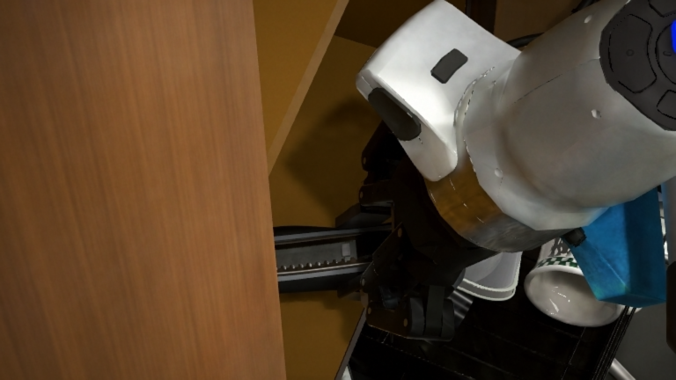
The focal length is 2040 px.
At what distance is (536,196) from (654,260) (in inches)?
5.13

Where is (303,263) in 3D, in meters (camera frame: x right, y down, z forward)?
(-0.020, 0.042, 1.177)

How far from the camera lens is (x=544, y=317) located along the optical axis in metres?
1.790

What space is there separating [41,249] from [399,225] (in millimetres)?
548

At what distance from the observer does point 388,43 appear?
1001 mm

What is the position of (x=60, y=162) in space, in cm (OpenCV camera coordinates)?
(-7.4, -0.7, 54.5)

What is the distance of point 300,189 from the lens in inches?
49.99

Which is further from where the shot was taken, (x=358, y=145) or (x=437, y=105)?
(x=358, y=145)

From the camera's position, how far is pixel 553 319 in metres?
1.788

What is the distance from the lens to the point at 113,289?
0.629 meters

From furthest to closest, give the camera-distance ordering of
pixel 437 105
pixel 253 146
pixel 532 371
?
pixel 532 371, pixel 437 105, pixel 253 146

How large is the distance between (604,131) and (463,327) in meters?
0.918

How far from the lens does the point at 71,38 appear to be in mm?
524

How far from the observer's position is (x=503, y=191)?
960 millimetres

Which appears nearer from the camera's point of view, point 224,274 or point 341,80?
point 224,274

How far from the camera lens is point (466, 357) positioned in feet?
5.820

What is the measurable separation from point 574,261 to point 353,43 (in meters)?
0.439
